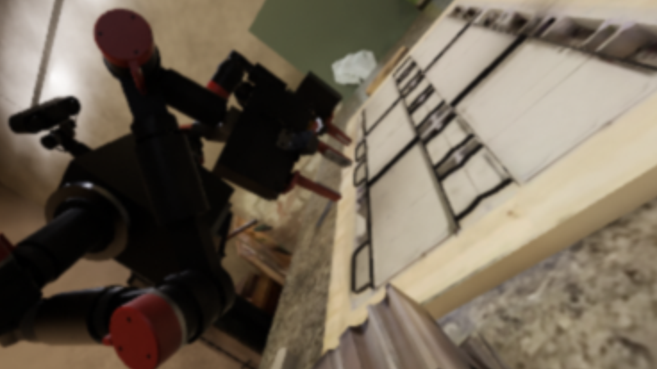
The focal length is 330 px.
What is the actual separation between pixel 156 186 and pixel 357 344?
26.0 cm

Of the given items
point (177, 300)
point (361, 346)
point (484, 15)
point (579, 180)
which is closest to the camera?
point (361, 346)

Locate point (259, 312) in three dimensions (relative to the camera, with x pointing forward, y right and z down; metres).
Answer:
(0.971, -0.213, 0.381)

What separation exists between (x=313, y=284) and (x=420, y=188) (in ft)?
0.745

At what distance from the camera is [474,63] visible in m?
0.482

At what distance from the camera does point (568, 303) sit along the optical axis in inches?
8.30

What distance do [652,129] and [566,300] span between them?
0.108 m

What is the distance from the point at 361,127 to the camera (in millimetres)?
788

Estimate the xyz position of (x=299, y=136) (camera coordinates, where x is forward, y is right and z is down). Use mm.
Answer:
(426, -42, -61)

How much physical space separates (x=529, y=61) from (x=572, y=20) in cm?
5.2

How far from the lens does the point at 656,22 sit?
0.268 m

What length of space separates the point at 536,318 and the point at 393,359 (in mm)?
116

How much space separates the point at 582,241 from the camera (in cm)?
22.8

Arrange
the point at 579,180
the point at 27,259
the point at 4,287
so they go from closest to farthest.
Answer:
1. the point at 579,180
2. the point at 4,287
3. the point at 27,259

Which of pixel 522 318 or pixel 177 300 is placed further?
pixel 177 300

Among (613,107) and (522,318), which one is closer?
(522,318)

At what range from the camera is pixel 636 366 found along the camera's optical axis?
172 millimetres

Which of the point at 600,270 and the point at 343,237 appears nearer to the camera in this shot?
the point at 600,270

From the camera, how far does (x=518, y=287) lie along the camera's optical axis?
0.791ft

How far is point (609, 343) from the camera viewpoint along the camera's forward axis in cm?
18.5

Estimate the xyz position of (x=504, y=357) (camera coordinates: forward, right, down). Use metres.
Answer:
(0.219, 0.102, 0.104)

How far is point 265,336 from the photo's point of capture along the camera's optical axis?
36.52 inches

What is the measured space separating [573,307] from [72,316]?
17.79 inches
